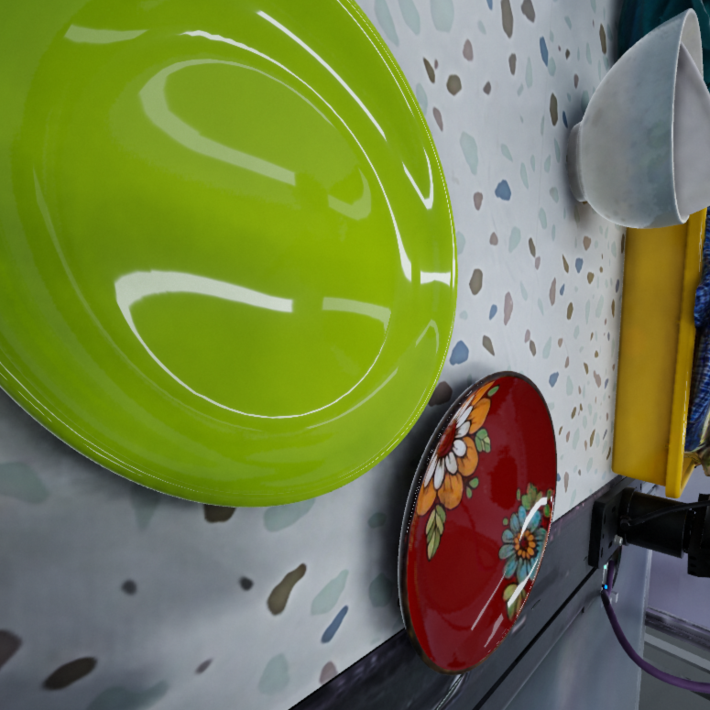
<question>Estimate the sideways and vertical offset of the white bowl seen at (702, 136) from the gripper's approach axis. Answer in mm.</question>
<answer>Move 182 millimeters right and 210 millimeters up.</answer>
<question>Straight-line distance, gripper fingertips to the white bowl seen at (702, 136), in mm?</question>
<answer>About 309 millimeters.</answer>
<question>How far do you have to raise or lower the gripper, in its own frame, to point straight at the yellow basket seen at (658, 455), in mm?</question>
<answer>Go 16 millimeters down.</answer>
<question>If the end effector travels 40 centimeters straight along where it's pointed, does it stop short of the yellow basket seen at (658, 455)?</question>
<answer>no</answer>
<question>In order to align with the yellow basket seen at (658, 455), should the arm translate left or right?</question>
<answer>For the yellow basket seen at (658, 455), it's right.</answer>
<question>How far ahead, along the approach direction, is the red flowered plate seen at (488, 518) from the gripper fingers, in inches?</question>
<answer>4.9 inches forward.</answer>
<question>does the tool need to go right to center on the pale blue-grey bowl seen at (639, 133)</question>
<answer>yes</answer>
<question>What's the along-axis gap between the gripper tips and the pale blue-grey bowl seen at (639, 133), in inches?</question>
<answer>5.8 inches or so.</answer>
